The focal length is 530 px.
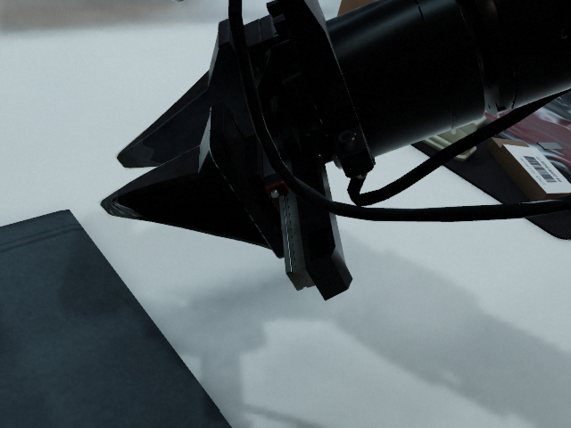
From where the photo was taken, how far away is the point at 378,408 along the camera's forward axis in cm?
25.5

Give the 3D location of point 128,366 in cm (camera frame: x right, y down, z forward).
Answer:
(-7.0, 6.7, 23.3)

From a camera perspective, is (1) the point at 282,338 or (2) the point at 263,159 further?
(1) the point at 282,338

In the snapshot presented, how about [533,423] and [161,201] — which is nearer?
[161,201]

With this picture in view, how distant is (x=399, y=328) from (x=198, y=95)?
0.557ft

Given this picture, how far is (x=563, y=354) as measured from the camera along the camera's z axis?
0.313m

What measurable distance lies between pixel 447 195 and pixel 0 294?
0.322 m

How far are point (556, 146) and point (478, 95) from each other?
38.9 centimetres

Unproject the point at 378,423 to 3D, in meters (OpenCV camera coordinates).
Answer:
(0.044, 0.099, 0.249)

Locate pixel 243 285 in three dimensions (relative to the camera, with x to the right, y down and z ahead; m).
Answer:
(-0.024, 0.041, 0.298)

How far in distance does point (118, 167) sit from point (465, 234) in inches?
9.91

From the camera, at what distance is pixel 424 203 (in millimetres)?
407

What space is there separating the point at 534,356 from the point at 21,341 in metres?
0.273

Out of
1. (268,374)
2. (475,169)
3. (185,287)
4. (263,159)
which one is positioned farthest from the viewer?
(475,169)

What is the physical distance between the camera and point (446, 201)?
416mm

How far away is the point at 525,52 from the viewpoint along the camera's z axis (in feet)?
0.576

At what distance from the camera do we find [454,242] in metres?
0.376

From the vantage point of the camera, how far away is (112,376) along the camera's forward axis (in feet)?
0.745

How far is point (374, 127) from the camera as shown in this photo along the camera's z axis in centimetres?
19.1

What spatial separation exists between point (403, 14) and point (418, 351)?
0.600ft

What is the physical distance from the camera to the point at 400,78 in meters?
0.182

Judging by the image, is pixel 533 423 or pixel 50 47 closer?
pixel 533 423

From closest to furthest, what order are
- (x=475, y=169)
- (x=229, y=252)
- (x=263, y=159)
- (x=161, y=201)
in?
(x=263, y=159), (x=161, y=201), (x=229, y=252), (x=475, y=169)
